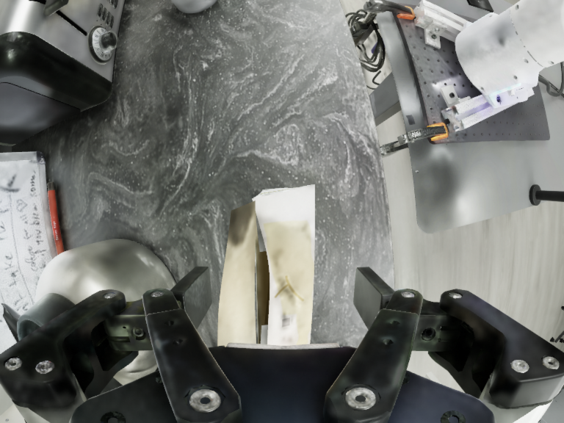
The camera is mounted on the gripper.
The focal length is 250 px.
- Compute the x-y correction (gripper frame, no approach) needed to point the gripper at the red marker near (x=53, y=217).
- 33.1 centimeters to the left / 1.6 centimeters up
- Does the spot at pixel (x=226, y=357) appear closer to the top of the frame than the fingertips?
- no
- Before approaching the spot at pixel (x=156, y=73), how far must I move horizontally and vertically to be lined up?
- 16.0 centimeters to the left / 19.8 centimeters up
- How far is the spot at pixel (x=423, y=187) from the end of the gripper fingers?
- 37.7 centimeters
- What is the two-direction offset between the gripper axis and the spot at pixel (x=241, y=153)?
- 4.4 centimeters to the left / 8.6 centimeters up
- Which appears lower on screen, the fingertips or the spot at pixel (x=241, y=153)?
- the fingertips
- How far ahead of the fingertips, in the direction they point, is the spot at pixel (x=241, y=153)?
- 14.7 centimeters
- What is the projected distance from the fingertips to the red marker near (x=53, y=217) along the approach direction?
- 12.9 centimeters
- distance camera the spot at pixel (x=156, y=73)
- 26.1 centimeters
